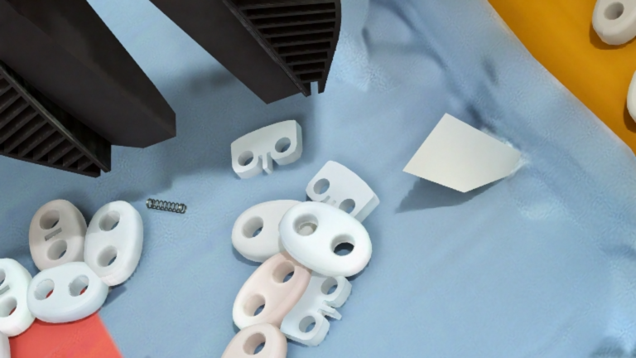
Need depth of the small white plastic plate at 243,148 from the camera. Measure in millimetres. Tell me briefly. Looks like 572 mm.
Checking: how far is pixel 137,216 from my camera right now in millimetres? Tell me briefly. Close to 577 mm.
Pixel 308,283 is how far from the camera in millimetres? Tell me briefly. Depth: 541 mm.
